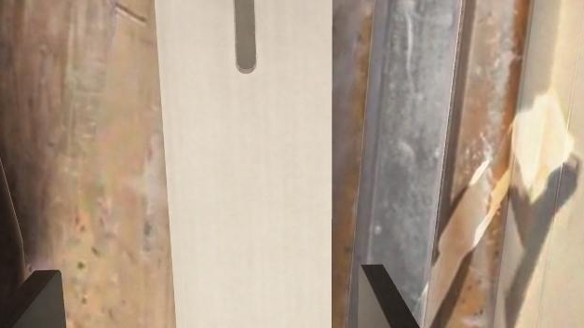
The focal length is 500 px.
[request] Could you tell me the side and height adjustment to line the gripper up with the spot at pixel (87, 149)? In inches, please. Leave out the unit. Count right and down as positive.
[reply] [-3.3, -0.3]
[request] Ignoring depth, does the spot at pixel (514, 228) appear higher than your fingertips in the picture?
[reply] yes
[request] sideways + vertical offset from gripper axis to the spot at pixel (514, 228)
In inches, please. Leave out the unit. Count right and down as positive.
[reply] [+6.6, +1.6]
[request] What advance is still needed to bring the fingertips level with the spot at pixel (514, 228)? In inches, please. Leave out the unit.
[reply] 5.2
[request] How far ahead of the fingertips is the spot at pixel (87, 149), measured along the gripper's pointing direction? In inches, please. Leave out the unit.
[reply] 5.6
